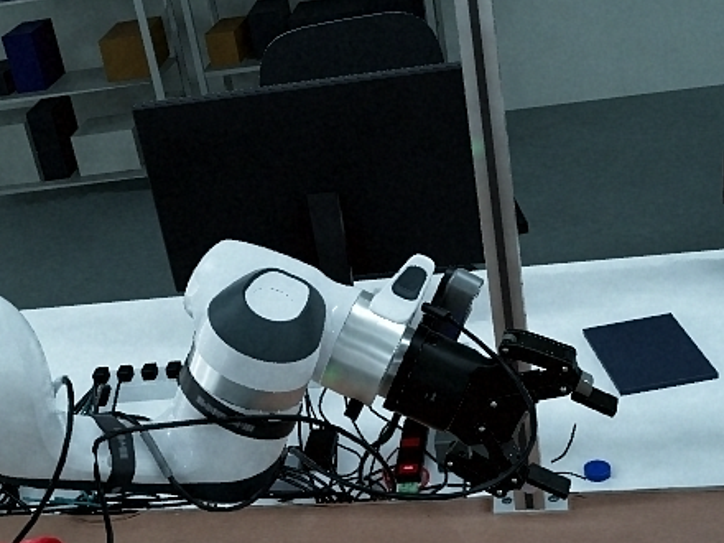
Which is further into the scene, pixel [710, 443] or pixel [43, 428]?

pixel [710, 443]

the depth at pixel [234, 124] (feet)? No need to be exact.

6

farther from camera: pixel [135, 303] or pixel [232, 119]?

pixel [135, 303]

